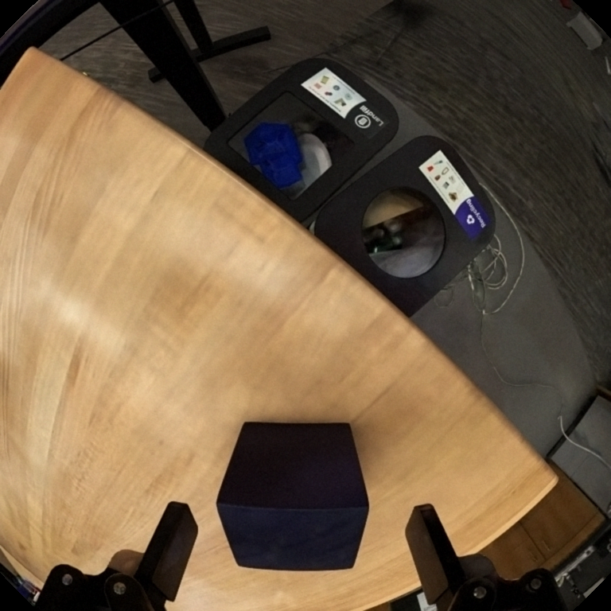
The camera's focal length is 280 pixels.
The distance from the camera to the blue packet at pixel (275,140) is 0.574 meters.
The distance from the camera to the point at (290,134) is 0.578 meters.
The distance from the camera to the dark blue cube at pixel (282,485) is 0.080 meters.
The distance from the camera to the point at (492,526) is 0.145 meters.
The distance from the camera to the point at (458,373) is 0.116 meters.
